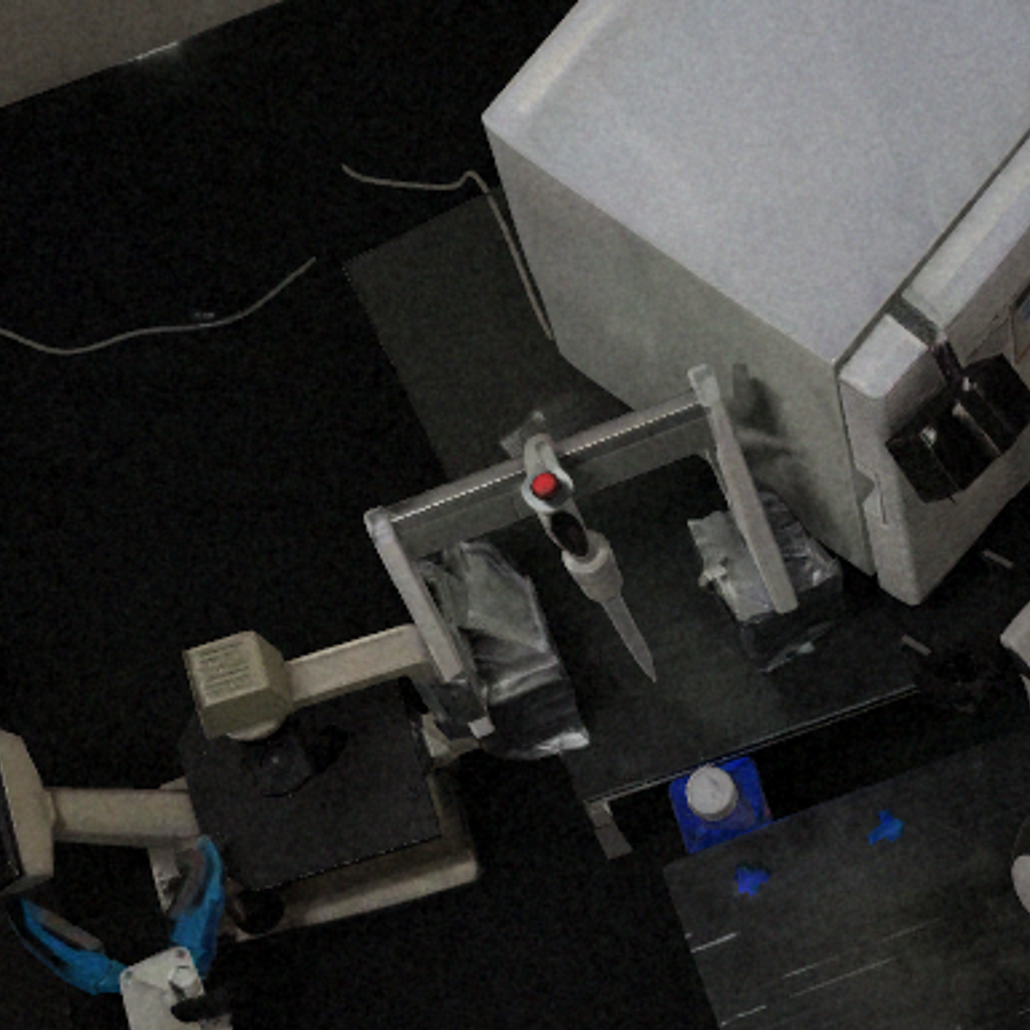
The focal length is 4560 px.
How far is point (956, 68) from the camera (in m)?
3.386
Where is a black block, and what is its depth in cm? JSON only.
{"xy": [943, 466], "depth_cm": 332.9}
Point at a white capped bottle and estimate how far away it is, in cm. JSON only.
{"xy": [747, 785], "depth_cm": 371.6}
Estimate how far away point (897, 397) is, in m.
3.329
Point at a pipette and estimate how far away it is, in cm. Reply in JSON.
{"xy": [571, 531], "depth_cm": 343.5}
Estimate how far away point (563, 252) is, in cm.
355.3
